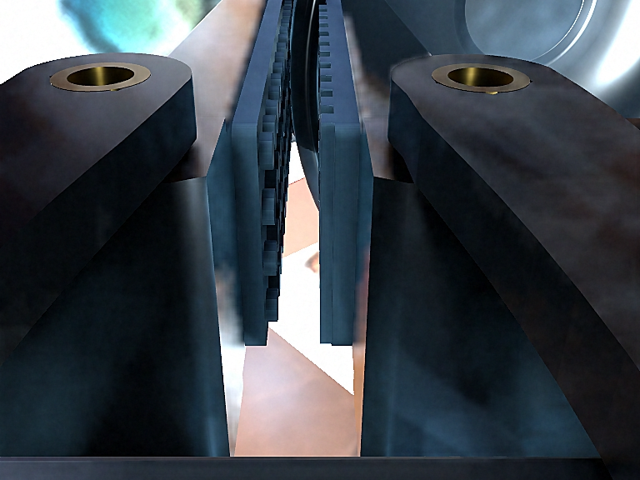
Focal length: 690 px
Input: How far apart, point to point, are the point at (x=397, y=332) and the point at (x=279, y=352)? In m, please. Digits only.
Output: 0.241
Input: How distant is the point at (x=338, y=38) from the point at (x=365, y=66)? In m, please. Digits only.
Output: 0.014
Input: How much distance separates the camera from the point at (x=338, y=38)? In m, please. Digits only.
Output: 0.077
